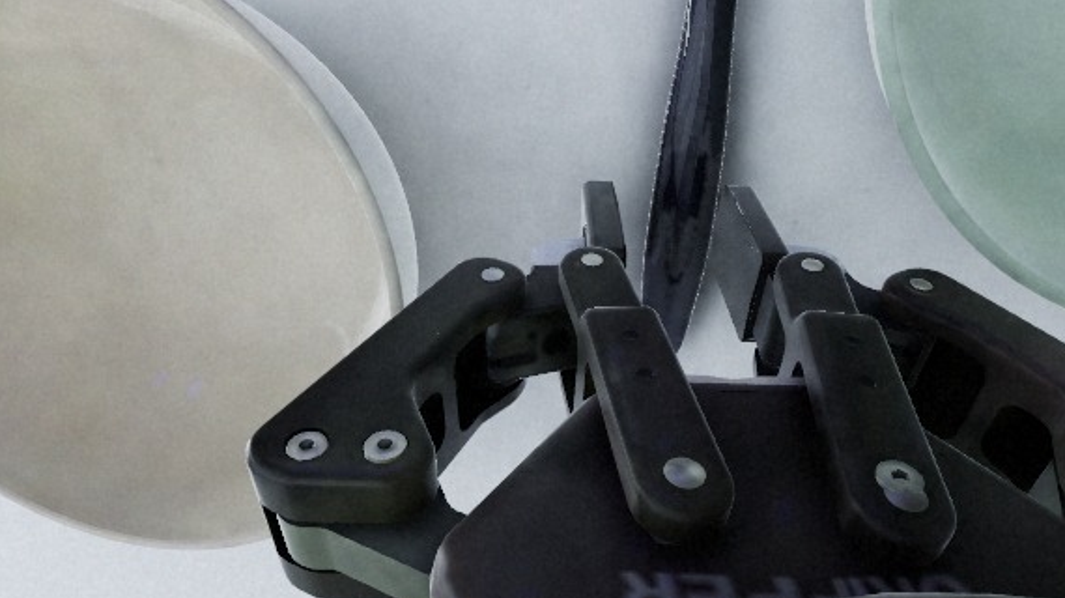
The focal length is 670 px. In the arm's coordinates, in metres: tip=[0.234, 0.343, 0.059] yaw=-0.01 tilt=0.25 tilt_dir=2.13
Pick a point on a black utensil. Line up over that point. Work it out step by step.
Black utensil: at (679, 228)
Going straight down, the gripper lands at: (661, 199)
Offset right in the picture ≈ 0.006 m
Offset up in the picture ≈ -0.008 m
Picture right, in the arm's axes = (cos(yaw), sin(yaw)) = (cos(-0.01), sin(-0.01)) = (1.000, -0.010)
Picture up, in the arm's axes = (-sin(yaw), cos(yaw)) = (0.010, 1.000)
Move = offset right * picture right + offset up * picture up = 0.006 * (1.000, -0.010) + (-0.008) * (0.010, 1.000) = (0.006, -0.008) m
Goal = tip + move = (0.234, 0.343) + (0.006, -0.008) = (0.240, 0.335) m
Distance to move = sqrt(0.006^2 + (-0.008)^2) = 0.010 m
Lined up before moving (within 0.02 m)? 0.010 < 0.02, so yes
